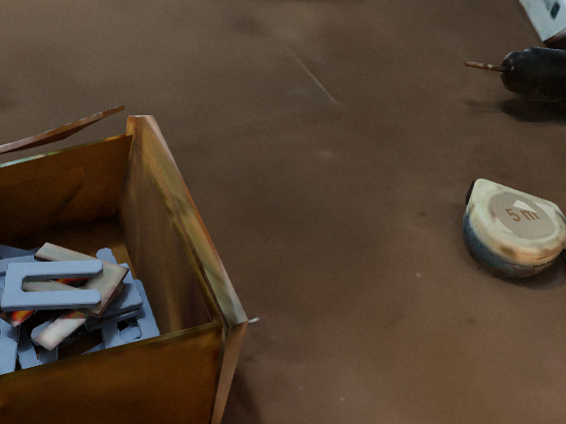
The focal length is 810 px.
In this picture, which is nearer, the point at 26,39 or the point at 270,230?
the point at 270,230

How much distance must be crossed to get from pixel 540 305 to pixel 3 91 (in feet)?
1.333

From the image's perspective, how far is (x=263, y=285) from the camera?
19.60 inches

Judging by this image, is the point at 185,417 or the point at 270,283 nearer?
the point at 185,417

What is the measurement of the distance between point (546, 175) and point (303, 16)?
0.264 m

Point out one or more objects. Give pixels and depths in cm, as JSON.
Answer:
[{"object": "u-shaped packer", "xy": [33, 299], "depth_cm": 41.2}, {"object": "white tape measure", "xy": [527, 249], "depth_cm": 51.5}]

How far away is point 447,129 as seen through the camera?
0.647 m

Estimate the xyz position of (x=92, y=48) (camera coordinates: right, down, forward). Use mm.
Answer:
(-154, -132, 648)

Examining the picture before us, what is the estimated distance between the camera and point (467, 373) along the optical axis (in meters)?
0.475

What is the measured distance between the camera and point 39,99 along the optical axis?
23.27 inches

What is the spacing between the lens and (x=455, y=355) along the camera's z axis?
48.3 centimetres

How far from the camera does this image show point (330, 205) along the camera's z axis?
1.835ft

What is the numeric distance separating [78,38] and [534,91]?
1.222 ft

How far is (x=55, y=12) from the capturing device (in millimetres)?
677

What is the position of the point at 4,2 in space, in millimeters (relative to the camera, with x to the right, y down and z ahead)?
(-235, -177, 676)

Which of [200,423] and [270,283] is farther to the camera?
[270,283]

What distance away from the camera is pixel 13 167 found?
1.407ft

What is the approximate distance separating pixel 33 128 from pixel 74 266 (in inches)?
6.88
